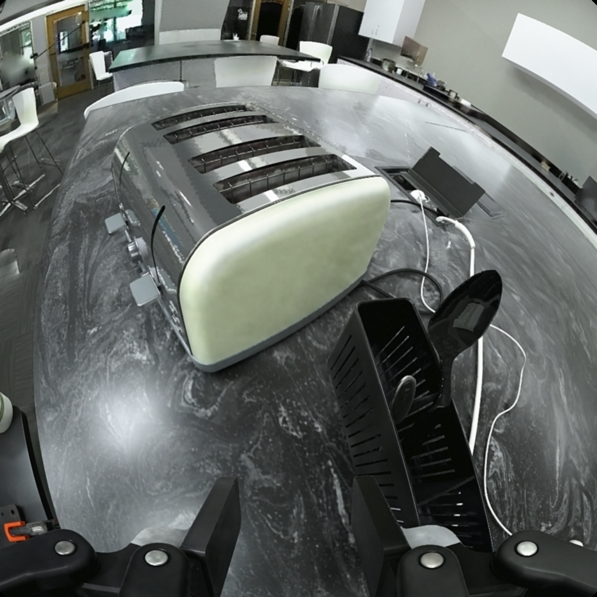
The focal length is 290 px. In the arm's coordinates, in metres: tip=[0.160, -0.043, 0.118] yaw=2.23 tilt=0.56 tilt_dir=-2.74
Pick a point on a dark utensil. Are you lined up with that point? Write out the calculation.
Dark utensil: pixel (401, 406)
Going straight down, the gripper lands at: (265, 485)
Offset right in the image ≈ 0.084 m
Offset up in the image ≈ 0.051 m
Image right, in the arm's axes = (cos(yaw), sin(yaw)) = (cos(2.23), sin(2.23)) = (-0.612, 0.790)
Image up, in the arm's axes = (-sin(yaw), cos(yaw)) = (-0.790, -0.612)
Move = offset right * image right + offset up * image up = 0.084 * (-0.612, 0.790) + 0.051 * (-0.790, -0.612) = (-0.092, 0.035) m
Goal = tip + move = (0.160, -0.043) + (-0.092, 0.035) = (0.068, -0.008) m
Length of the move = sqrt((-0.092)^2 + 0.035^2) = 0.098 m
Lined up (within 0.02 m)? 0.098 >= 0.02, so no
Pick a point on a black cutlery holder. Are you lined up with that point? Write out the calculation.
Black cutlery holder: pixel (361, 341)
Going straight down, the gripper lands at: (265, 485)
Offset right in the image ≈ 0.066 m
Offset up in the image ≈ 0.110 m
Image right, in the arm's axes = (cos(yaw), sin(yaw)) = (cos(2.23), sin(2.23)) = (-0.612, 0.790)
Image up, in the arm's axes = (-sin(yaw), cos(yaw)) = (-0.790, -0.612)
Move = offset right * image right + offset up * image up = 0.066 * (-0.612, 0.790) + 0.110 * (-0.790, -0.612) = (-0.127, -0.015) m
Goal = tip + move = (0.160, -0.043) + (-0.127, -0.015) = (0.033, -0.058) m
Length of the move = sqrt((-0.127)^2 + (-0.015)^2) = 0.128 m
Lined up (within 0.02 m)? 0.128 >= 0.02, so no
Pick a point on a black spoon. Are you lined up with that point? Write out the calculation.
Black spoon: pixel (451, 339)
Going straight down, the gripper lands at: (265, 485)
Offset right in the image ≈ 0.137 m
Offset up in the image ≈ 0.103 m
Image right, in the arm's axes = (cos(yaw), sin(yaw)) = (cos(2.23), sin(2.23)) = (-0.612, 0.790)
Image up, in the arm's axes = (-sin(yaw), cos(yaw)) = (-0.790, -0.612)
Move = offset right * image right + offset up * image up = 0.137 * (-0.612, 0.790) + 0.103 * (-0.790, -0.612) = (-0.165, 0.045) m
Goal = tip + move = (0.160, -0.043) + (-0.165, 0.045) = (-0.005, 0.002) m
Length of the move = sqrt((-0.165)^2 + 0.045^2) = 0.171 m
Lined up (within 0.02 m)? 0.171 >= 0.02, so no
